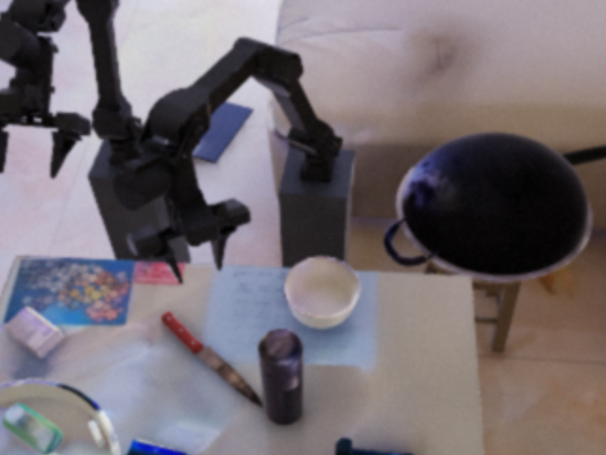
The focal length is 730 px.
Query: Please estimate how far the green rounded block near x=32, y=427 lies from the black wok near x=529, y=228. Give it in m. Digits only.
Result: 0.94
Query: Ignore everything else; how wide is the white round container (m)? Digits only.
Result: 0.13
Query: Work out whether the green rounded block near x=32, y=427 or the blue flower-patterned rectangle is the more distant one.
Result: blue flower-patterned rectangle
Query: Where along the depth axis is the white round container, counting from the camera (m)? Digits only.
Result: 1.28
